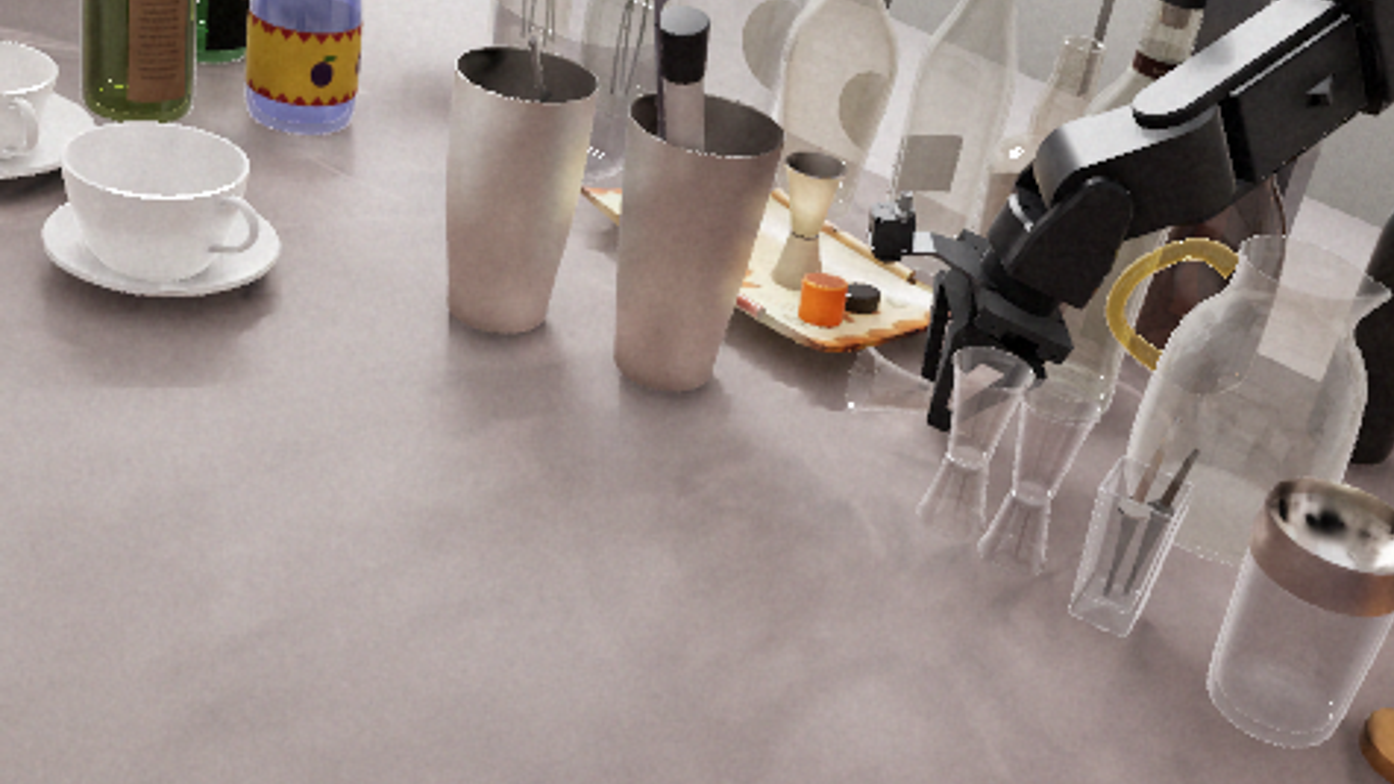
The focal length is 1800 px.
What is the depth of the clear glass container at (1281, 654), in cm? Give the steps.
Real span ≈ 7.7 cm
Edges: (1221, 628), (1358, 689)
Span in pixels = √((1358 - 1221)² + (689 - 628)²) = 150 px
Distance from the camera = focal length · real span / span in pixels = 1800 · 7.7 / 150 = 92.4 cm
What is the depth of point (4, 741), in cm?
75.7
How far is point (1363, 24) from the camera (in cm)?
108.7
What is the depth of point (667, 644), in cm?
91.2
